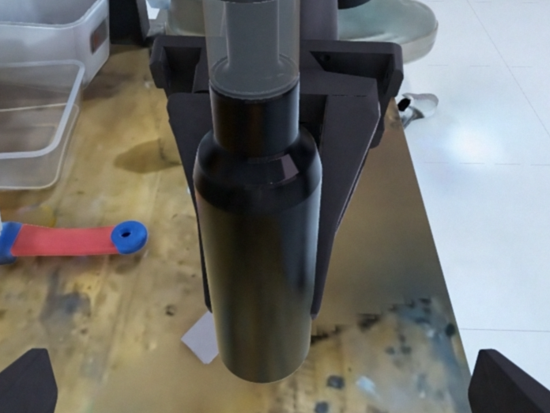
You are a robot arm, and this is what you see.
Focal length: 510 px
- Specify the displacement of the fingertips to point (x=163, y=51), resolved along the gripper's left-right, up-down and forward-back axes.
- 4 centimetres left, then 3 centimetres up, then 13 centimetres forward
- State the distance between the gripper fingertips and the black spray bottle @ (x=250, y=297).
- 5 centimetres
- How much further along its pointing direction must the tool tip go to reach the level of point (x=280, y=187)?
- 4 centimetres
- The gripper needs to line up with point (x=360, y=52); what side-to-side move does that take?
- 4 centimetres right
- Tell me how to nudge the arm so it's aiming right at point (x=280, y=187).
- 0 centimetres right, then 2 centimetres up
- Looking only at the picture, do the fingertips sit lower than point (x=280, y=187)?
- yes
